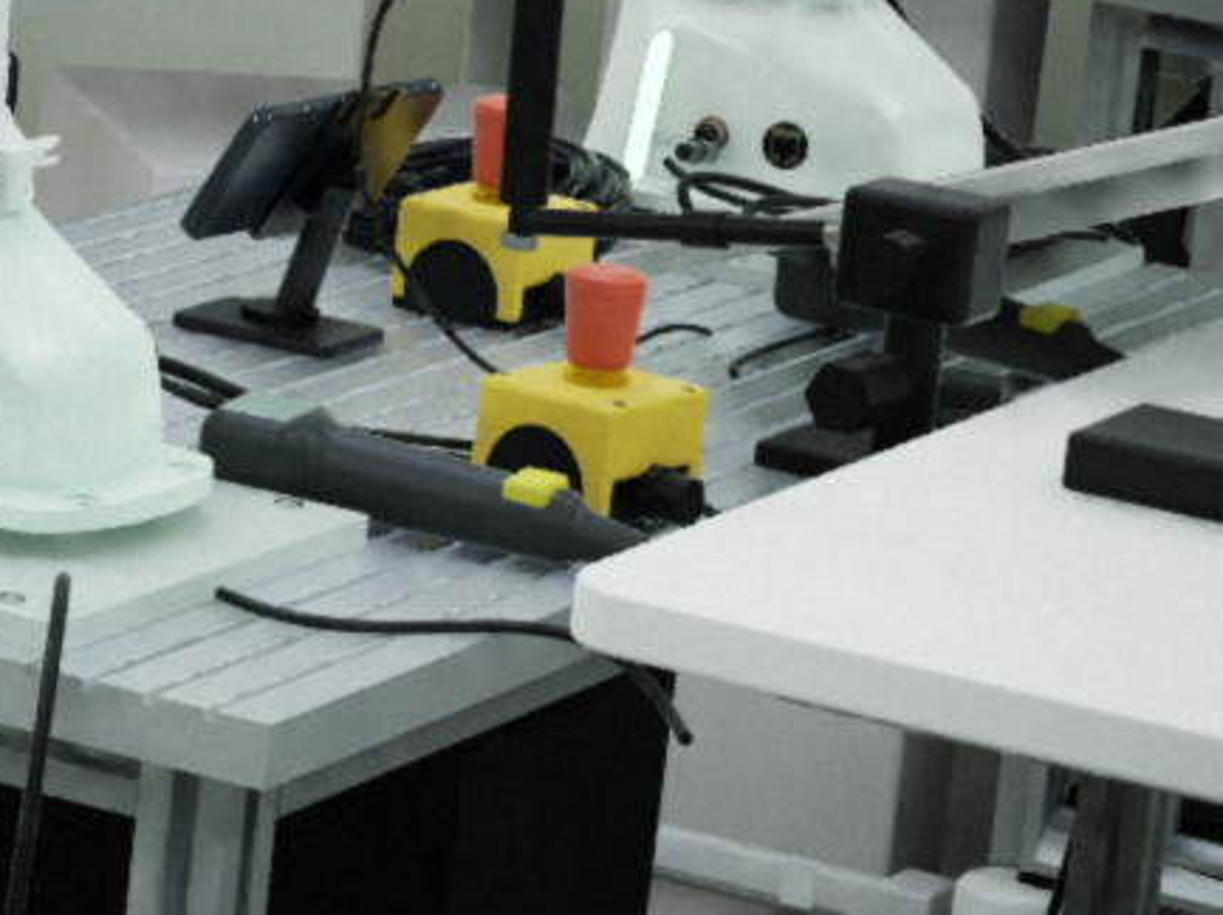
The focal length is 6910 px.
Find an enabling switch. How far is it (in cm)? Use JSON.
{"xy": [365, 475], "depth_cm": 277.3}
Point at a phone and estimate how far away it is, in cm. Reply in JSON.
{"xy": [255, 168], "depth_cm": 304.6}
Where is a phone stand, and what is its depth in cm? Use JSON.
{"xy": [320, 199], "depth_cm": 308.5}
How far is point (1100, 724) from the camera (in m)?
2.47
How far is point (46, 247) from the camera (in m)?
2.70
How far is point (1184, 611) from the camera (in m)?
2.61
